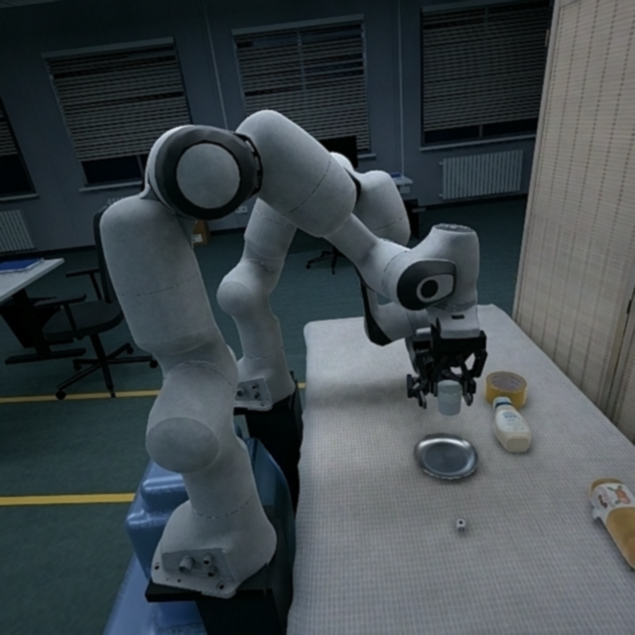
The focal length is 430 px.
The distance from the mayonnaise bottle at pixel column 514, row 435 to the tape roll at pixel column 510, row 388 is 9 inches.
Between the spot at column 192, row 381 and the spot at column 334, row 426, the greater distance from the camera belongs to the spot at column 334, row 426.
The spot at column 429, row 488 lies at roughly 35 inches from the camera.
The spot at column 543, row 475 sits 35 inches from the camera.
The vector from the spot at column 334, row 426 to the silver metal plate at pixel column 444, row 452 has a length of 11 inches.
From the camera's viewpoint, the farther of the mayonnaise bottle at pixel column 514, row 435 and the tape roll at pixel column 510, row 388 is the tape roll.
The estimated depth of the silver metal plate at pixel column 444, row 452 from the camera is 38 inches.
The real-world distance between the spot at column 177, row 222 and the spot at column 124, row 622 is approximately 46 inches.
